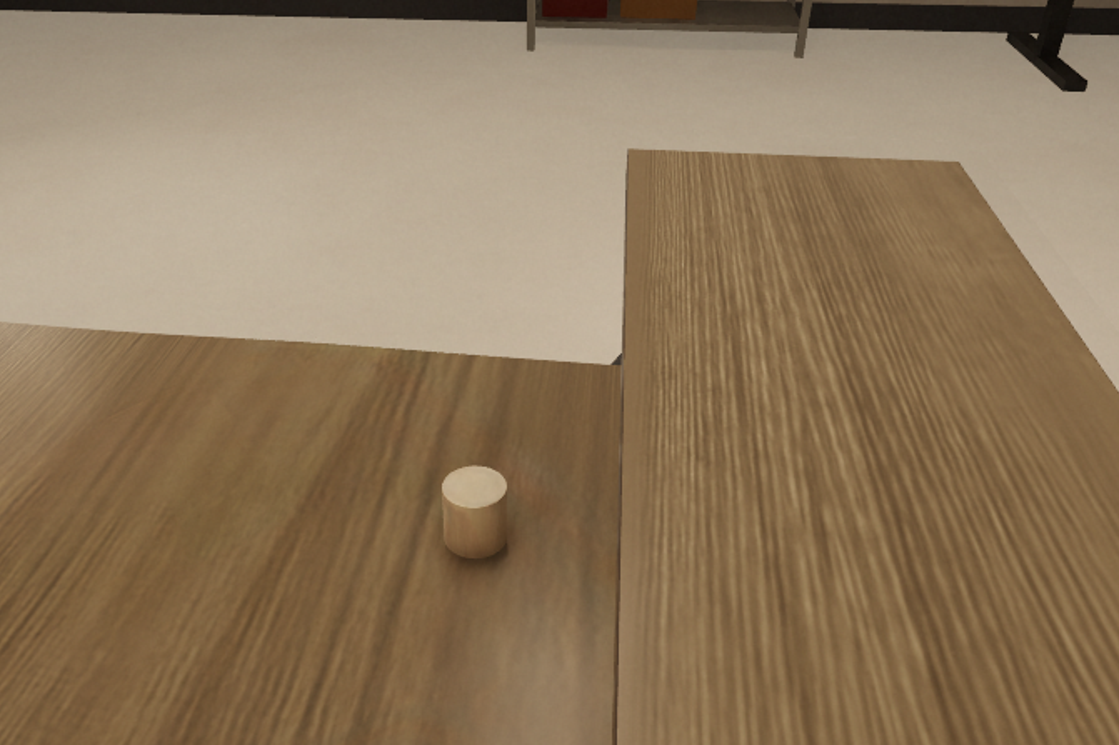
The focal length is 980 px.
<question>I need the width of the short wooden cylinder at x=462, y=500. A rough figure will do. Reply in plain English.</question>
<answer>Just about 3 centimetres.</answer>
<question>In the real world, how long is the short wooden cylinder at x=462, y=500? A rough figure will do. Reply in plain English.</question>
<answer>close to 4 centimetres</answer>
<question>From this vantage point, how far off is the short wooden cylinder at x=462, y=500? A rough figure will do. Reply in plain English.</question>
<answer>About 42 centimetres from the camera.</answer>
